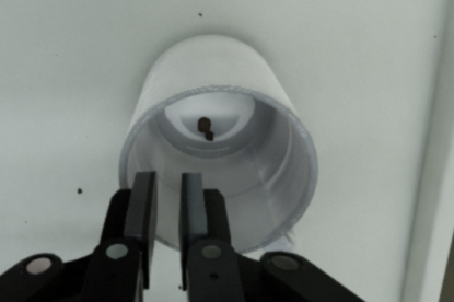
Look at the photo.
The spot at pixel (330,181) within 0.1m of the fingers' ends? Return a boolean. false
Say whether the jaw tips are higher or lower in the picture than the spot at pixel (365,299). higher
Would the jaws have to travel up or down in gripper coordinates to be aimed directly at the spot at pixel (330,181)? down
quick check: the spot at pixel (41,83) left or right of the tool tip left
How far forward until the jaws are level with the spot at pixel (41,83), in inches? ~4.6in
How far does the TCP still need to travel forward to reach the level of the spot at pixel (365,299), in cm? ~10.8cm
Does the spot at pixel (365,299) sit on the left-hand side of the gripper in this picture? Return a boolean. false
